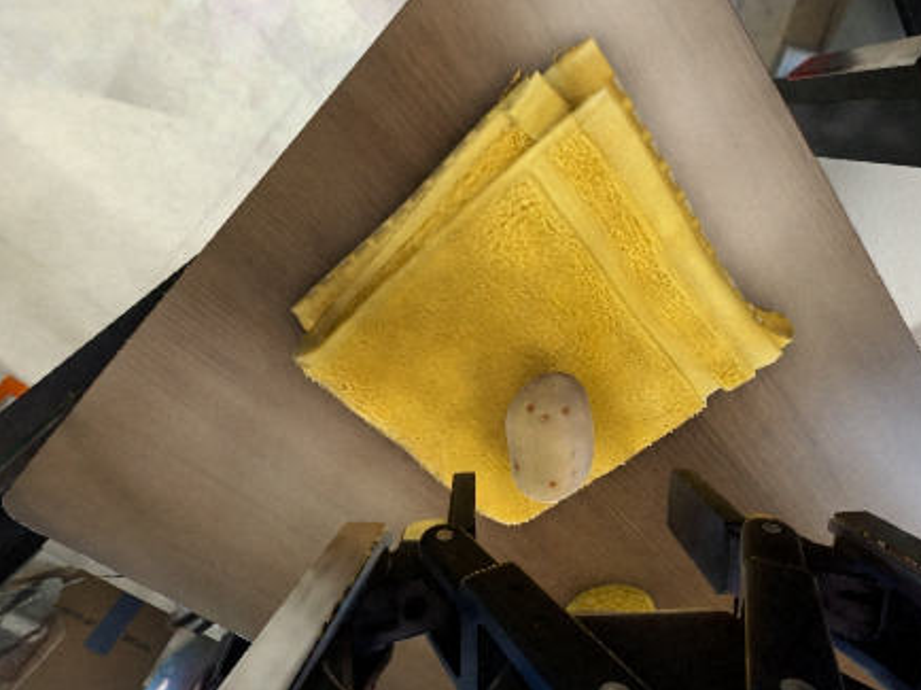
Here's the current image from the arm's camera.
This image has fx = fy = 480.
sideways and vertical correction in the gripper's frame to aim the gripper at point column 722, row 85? Move the gripper 2.7 inches right and 5.8 inches up.
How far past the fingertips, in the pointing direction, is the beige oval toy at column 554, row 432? The beige oval toy at column 554, row 432: 1.3 inches.
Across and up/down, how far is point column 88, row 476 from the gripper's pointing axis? The sideways and vertical offset from the gripper's axis to point column 88, row 476 is 10.0 inches left and 1.6 inches down.
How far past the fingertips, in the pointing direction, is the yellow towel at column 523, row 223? The yellow towel at column 523, row 223: 2.0 inches.
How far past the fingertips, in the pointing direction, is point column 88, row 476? Point column 88, row 476: 4.3 inches.
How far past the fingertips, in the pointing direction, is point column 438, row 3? Point column 438, row 3: 1.9 inches.
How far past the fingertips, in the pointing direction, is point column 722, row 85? Point column 722, row 85: 2.2 inches.
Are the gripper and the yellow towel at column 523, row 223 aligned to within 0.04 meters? no
